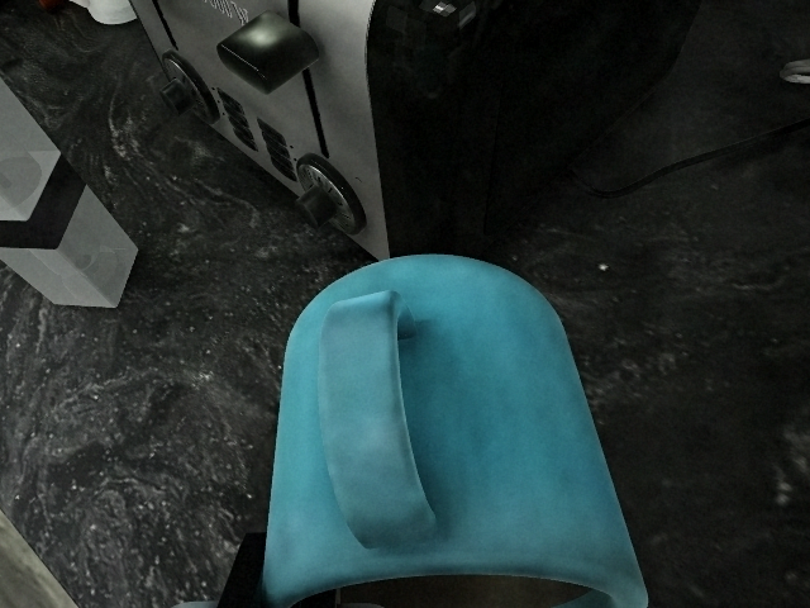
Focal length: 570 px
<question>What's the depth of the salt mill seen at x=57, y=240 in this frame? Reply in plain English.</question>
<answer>Roughly 30.1 cm from the viewpoint.</answer>
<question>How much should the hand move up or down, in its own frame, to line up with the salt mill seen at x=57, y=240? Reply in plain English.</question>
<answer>Target offset 9.7 cm up.</answer>
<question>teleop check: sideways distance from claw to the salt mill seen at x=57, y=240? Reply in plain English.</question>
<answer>13.9 cm to the left, more or less.</answer>
